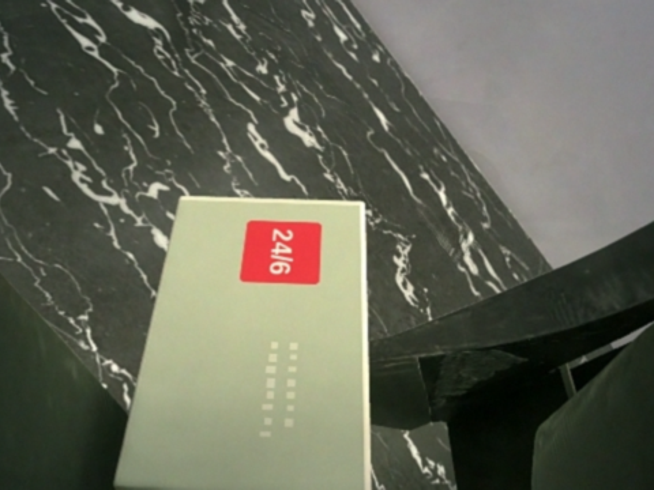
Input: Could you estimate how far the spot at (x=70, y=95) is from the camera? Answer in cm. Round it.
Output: Looking through the camera, the spot at (x=70, y=95) is about 35cm away.
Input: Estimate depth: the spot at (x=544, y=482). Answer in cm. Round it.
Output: The camera sees the spot at (x=544, y=482) at a depth of 9cm.
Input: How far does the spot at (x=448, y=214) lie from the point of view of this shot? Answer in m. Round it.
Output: The spot at (x=448, y=214) has a depth from the camera of 0.56m.
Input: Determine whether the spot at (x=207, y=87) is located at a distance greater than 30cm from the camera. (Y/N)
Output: Y
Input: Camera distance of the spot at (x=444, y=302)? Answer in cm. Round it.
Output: From the lens, the spot at (x=444, y=302) is about 48cm away.
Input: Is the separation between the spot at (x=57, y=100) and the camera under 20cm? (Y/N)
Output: N
